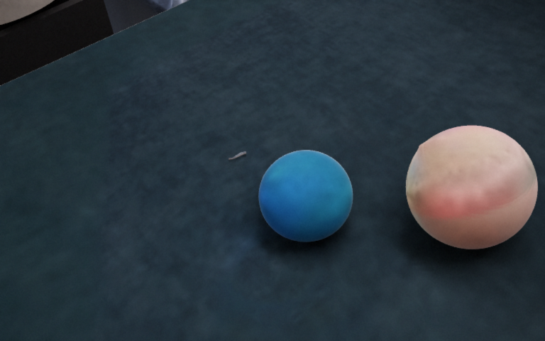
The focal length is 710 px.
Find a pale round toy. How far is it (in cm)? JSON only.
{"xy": [462, 199], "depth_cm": 33.2}
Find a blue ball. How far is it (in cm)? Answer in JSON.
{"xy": [311, 207], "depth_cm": 35.8}
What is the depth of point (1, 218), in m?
0.428
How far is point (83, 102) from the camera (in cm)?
50.6
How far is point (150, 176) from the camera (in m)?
0.440
